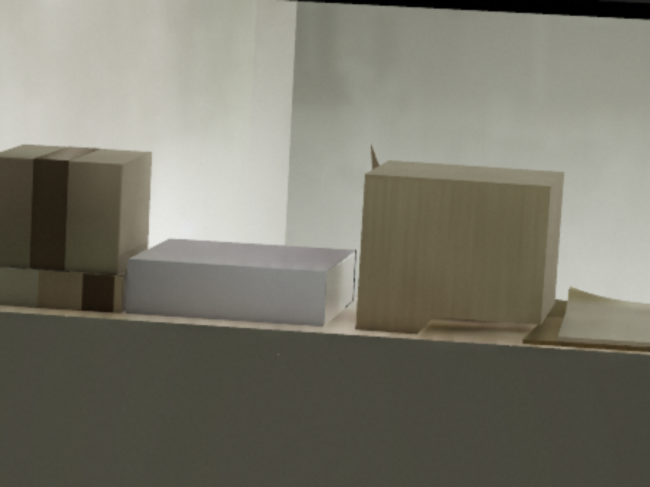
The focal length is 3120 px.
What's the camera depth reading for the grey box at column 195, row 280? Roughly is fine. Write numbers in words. four hundred five centimetres
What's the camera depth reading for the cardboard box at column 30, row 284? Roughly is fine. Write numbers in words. four hundred eight centimetres
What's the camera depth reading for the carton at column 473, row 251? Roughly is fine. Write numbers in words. three hundred ninety-eight centimetres
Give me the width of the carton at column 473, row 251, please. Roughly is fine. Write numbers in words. twenty-seven centimetres
